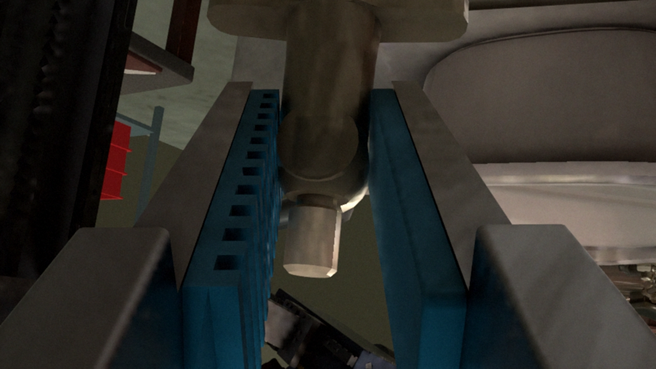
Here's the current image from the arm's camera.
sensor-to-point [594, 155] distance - 19 centimetres.
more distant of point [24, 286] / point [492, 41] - Point [24, 286].
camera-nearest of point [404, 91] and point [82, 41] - Point [404, 91].
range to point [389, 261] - 6 centimetres.
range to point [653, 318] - 104 centimetres.
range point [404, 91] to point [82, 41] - 55 centimetres.
